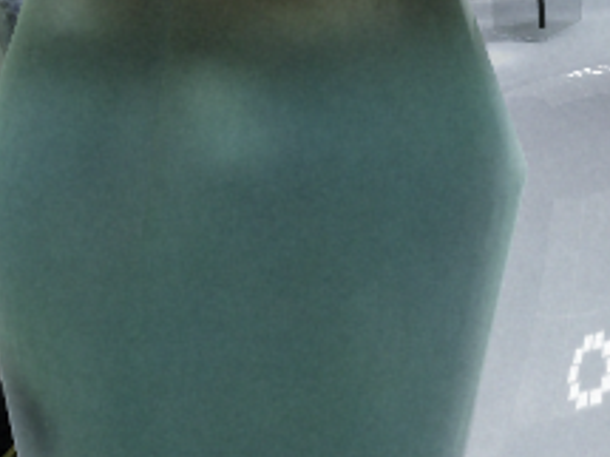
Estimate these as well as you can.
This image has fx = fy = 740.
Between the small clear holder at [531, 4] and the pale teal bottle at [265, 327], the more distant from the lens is the small clear holder.
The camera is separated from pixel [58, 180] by 4.1 cm.
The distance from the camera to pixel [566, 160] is 48.4 cm.
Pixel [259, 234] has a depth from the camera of 4.0 cm.
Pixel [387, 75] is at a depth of 4.3 cm.
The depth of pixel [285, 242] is 4.1 cm.
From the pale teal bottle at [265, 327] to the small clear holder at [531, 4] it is 54.6 cm.
